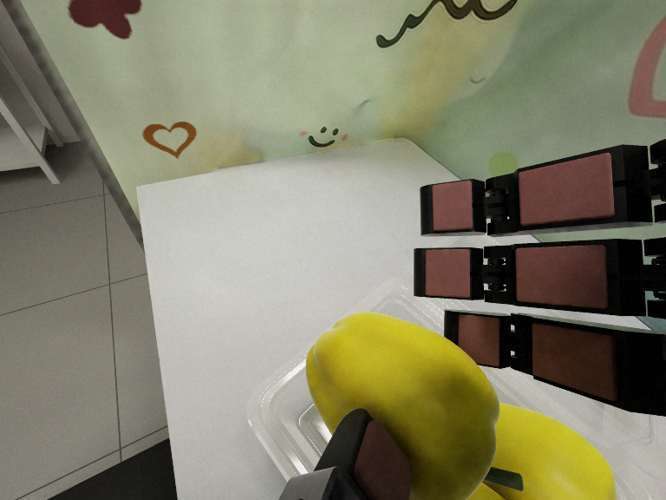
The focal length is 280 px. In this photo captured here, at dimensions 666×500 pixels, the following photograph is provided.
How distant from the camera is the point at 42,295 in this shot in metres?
1.042

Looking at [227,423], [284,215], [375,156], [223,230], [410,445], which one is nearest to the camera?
[410,445]

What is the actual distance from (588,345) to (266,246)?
0.989 feet

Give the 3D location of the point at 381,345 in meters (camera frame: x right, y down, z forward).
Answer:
(0.022, 0.043, 0.127)

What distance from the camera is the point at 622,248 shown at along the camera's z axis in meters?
0.104

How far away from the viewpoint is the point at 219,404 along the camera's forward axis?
0.230m

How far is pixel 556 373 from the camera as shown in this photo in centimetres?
12.1

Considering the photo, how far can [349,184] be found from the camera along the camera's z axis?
459 mm

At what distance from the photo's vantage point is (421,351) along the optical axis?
0.408 ft

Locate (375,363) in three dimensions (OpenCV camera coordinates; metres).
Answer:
(0.018, 0.048, 0.120)

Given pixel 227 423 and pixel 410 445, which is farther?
pixel 227 423

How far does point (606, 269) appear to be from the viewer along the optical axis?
0.345 ft

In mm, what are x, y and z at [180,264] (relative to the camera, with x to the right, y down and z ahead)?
(-170, 16, 316)

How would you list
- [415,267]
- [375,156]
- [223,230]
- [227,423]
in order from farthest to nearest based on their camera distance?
[375,156] > [223,230] > [227,423] > [415,267]

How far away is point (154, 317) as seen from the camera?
27.2cm

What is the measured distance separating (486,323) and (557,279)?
0.040 metres

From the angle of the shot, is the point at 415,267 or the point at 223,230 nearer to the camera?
the point at 415,267

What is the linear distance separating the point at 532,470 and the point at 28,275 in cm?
158.5

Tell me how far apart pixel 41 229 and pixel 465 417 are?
69.13 inches

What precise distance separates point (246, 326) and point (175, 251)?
0.133m

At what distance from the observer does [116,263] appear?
117.1 cm

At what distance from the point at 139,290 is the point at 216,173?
921 mm

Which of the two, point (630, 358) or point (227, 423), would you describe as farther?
point (227, 423)
